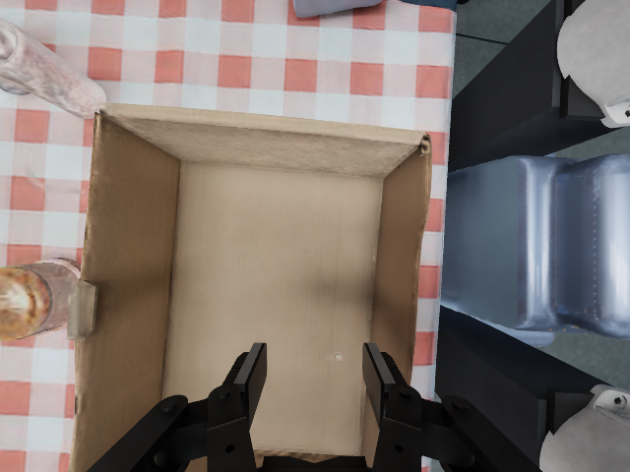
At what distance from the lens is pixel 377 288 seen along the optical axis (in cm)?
27.3

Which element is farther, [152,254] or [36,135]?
[36,135]

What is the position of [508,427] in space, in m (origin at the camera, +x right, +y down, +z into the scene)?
(0.268, 0.266, 0.332)

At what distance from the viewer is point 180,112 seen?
0.186 meters

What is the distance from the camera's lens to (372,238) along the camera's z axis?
0.287 meters

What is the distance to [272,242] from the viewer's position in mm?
286

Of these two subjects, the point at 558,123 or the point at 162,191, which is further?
the point at 558,123

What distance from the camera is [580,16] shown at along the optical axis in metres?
0.276

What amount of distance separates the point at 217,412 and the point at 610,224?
0.423 m

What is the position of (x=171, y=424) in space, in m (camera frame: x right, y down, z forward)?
(-0.050, 0.065, 0.083)

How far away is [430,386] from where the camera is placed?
11.36 inches

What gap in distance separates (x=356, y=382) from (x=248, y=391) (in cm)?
22.4

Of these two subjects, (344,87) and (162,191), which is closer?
(162,191)

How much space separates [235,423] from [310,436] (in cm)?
27.2

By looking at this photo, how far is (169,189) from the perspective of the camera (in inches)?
10.64

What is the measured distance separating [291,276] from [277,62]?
0.261 m

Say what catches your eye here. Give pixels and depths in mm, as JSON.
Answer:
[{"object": "cylindrical container", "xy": [31, 73], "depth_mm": 216}]

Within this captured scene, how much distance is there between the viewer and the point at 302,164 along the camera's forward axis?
26.6cm
